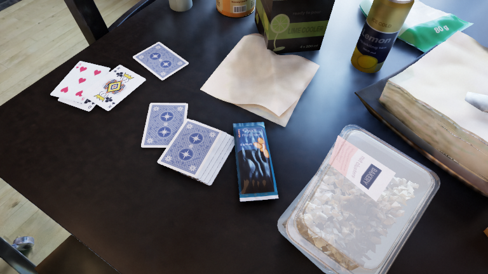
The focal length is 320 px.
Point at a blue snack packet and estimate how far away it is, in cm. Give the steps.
Location: (255, 147)
Edge pixels: (236, 163), (271, 159)
Apparent span = √((271 - 236)² + (163 - 159)²) = 35 px
Actual span ≈ 5.0 cm
Depth = focal length · actual span / apparent span = 320 · 5.0 / 35 = 45.7 cm
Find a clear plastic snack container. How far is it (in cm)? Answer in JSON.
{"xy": [358, 199], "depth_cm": 35.5}
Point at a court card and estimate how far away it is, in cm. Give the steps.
Location: (122, 80)
Edge pixels: (94, 102), (132, 71)
Apparent span = √((132 - 94)² + (102 - 71)²) = 49 px
Actual span ≈ 8.7 cm
Depth = focal length · actual span / apparent span = 320 · 8.7 / 49 = 56.8 cm
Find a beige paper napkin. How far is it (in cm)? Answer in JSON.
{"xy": [276, 89], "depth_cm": 52.6}
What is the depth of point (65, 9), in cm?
192.4
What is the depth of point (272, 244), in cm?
39.7
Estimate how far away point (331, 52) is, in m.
0.615
